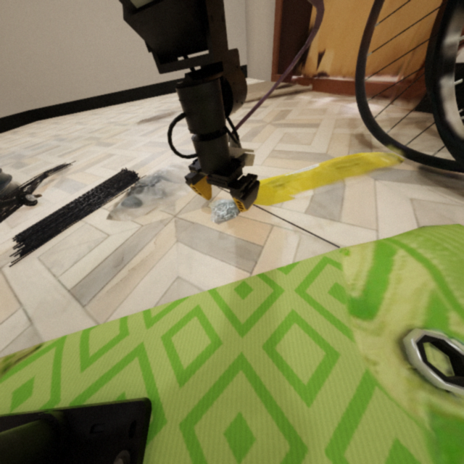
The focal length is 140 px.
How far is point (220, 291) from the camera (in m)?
0.217
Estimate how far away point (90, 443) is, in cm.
12.7
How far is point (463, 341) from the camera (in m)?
0.147
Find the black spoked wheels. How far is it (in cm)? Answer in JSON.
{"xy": [438, 88], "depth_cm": 22.9}
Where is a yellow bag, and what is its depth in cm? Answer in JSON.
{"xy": [336, 174], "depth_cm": 33.9}
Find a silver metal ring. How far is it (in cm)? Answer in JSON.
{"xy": [417, 339], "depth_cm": 14.5}
